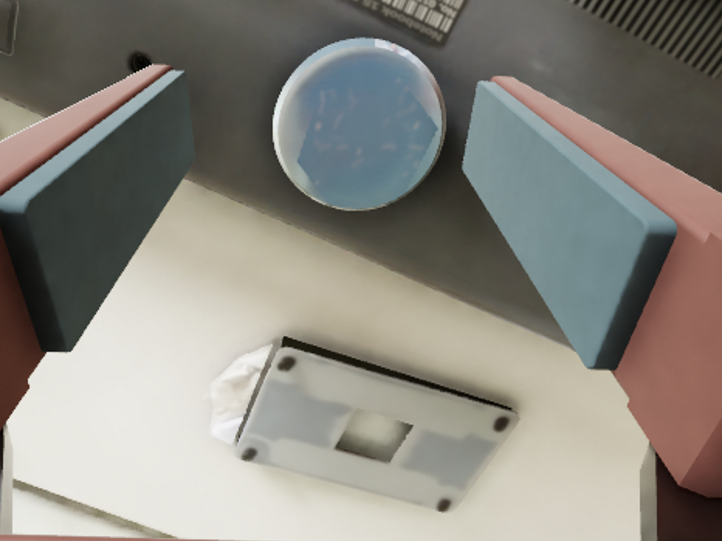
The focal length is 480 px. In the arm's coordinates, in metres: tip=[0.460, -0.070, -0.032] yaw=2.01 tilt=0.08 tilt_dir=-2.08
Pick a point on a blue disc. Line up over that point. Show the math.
Blue disc: at (375, 110)
Where the gripper would land: (332, 103)
Gap right in the image ≈ 0.010 m
Gap up in the image ≈ -0.002 m
Image right, in the arm's axes = (cos(yaw), sin(yaw)) = (cos(2.01), sin(2.01)) = (-0.425, 0.905)
Image up, in the arm's axes = (-sin(yaw), cos(yaw)) = (-0.905, -0.425)
Move = gap right × image right + gap up × image up = 0.010 × (-0.425, 0.905) + (-0.002) × (-0.905, -0.425) = (-0.002, 0.010) m
New position = tip + move = (0.460, -0.070) + (-0.002, 0.010) = (0.458, -0.060) m
Distance to move = √((-0.002)² + 0.010²) = 0.010 m
Lined up to begin with (within 0.02 m)? 0.010 < 0.02, so yes
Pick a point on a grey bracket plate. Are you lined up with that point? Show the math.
Grey bracket plate: at (315, 382)
Where the gripper would land: (332, 103)
Gap right in the image ≈ -0.003 m
Gap up in the image ≈ -0.115 m
Image right, in the arm's axes = (cos(yaw), sin(yaw)) = (cos(2.01), sin(2.01)) = (-0.425, 0.905)
Image up, in the arm's axes = (-sin(yaw), cos(yaw)) = (-0.905, -0.425)
Move = gap right × image right + gap up × image up = -0.003 × (-0.425, 0.905) + (-0.115) × (-0.905, -0.425) = (0.105, 0.046) m
New position = tip + move = (0.460, -0.070) + (0.105, 0.046) = (0.565, -0.024) m
Distance to move = √(0.105² + 0.046²) = 0.115 m
Lined up (within 0.02 m)? 0.115 ≥ 0.02, so no
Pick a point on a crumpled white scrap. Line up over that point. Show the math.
Crumpled white scrap: at (222, 425)
Where the gripper would land: (332, 103)
Gap right in the image ≈ -0.043 m
Gap up in the image ≈ -0.145 m
Image right, in the arm's axes = (cos(yaw), sin(yaw)) = (cos(2.01), sin(2.01)) = (-0.425, 0.905)
Image up, in the arm's axes = (-sin(yaw), cos(yaw)) = (-0.905, -0.425)
Move = gap right × image right + gap up × image up = -0.043 × (-0.425, 0.905) + (-0.145) × (-0.905, -0.425) = (0.150, 0.023) m
New position = tip + move = (0.460, -0.070) + (0.150, 0.023) = (0.610, -0.047) m
Distance to move = √(0.150² + 0.023²) = 0.152 m
Lined up to begin with (within 0.02 m)? 0.152 ≥ 0.02, so no
